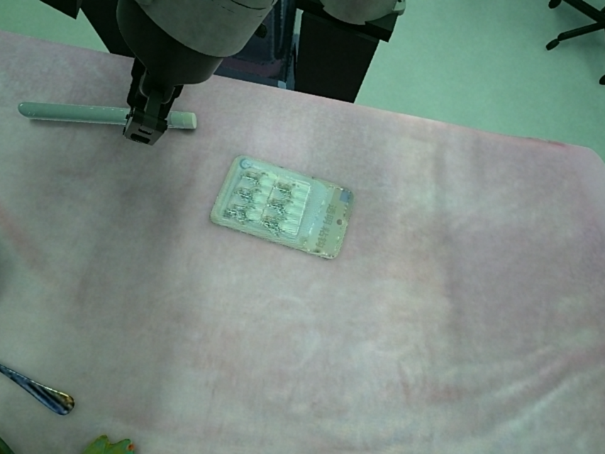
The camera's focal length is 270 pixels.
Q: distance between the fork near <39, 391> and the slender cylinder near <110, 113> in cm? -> 32.2
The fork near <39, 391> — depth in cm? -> 27.9
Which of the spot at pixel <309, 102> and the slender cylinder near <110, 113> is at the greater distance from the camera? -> spot at pixel <309, 102>
